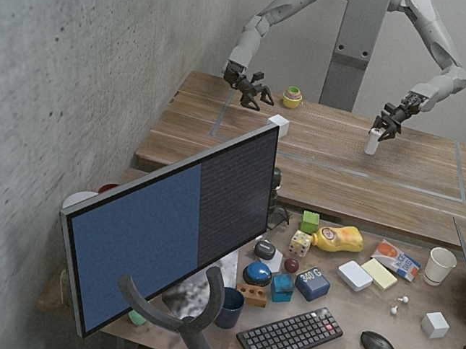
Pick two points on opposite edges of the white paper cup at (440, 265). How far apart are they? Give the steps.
Real size ≈ 12.5 cm
Edge pixels: (434, 285), (446, 249)
Size in pixels = √((446 - 434)² + (285 - 249)²) = 38 px
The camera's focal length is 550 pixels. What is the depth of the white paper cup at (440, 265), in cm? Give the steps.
Distance = focal length · real size / size in pixels = 550 · 12.5 / 38 = 180.9 cm
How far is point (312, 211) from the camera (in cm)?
329.4
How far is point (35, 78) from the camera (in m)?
1.180
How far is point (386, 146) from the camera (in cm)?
236.6
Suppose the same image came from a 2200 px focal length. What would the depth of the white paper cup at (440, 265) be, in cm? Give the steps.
Distance = focal length · real size / size in pixels = 2200 · 12.5 / 38 = 723.7 cm
